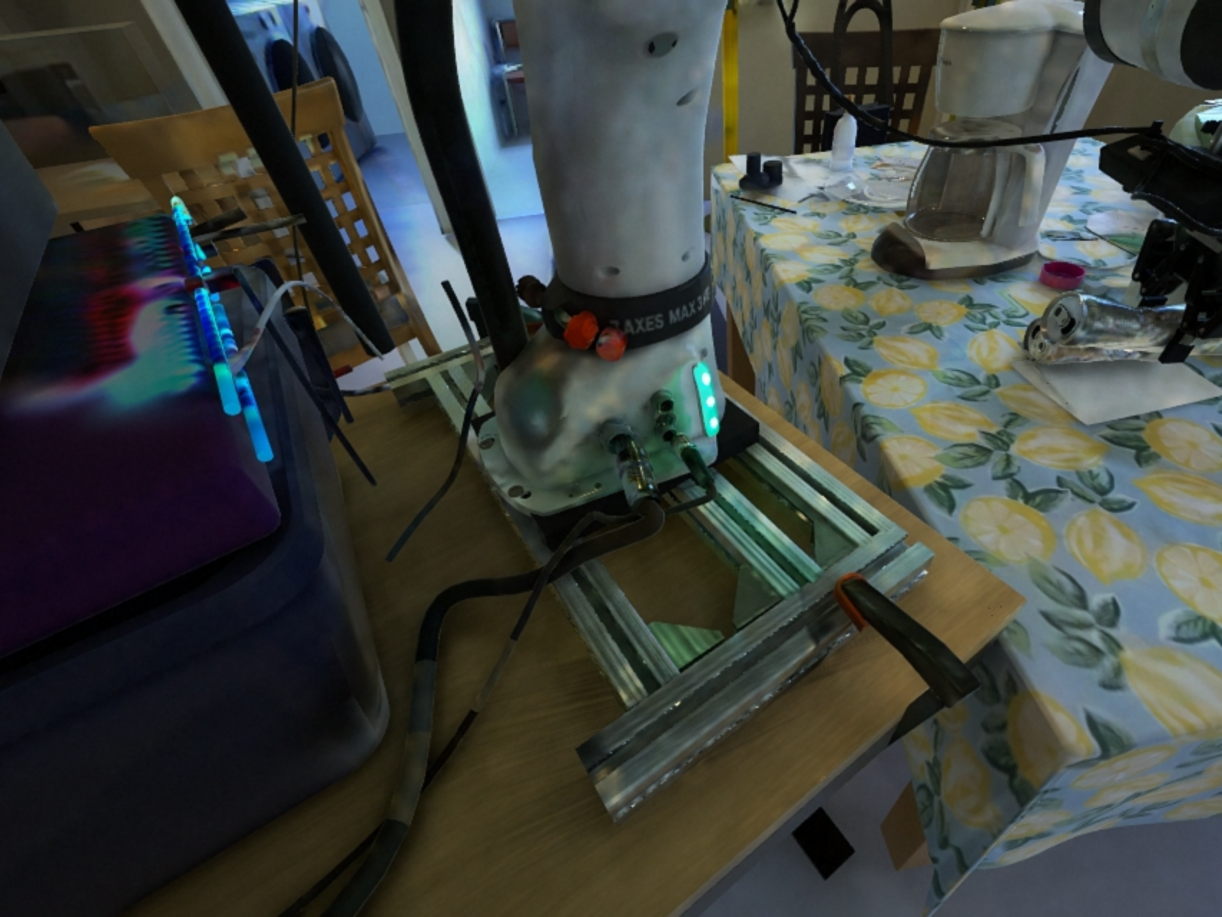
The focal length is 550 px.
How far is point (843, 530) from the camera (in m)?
0.416
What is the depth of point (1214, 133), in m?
0.453
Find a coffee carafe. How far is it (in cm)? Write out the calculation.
Location: (937, 211)
Edge pixels: (910, 193), (1041, 191)
Size in pixels = sqrt((1041 - 910)^2 + (193 - 191)^2) = 131 px
Physical size ≈ 17.7 cm
Distance = focal length * physical size / size in pixels = 550 * 17.7 / 131 = 74.3 cm
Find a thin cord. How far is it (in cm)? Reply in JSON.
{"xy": [553, 560], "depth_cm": 37.1}
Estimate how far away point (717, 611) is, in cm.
41.6
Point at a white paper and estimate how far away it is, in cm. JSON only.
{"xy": [1098, 403], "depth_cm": 61.6}
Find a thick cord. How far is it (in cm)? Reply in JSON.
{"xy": [370, 866], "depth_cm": 29.5}
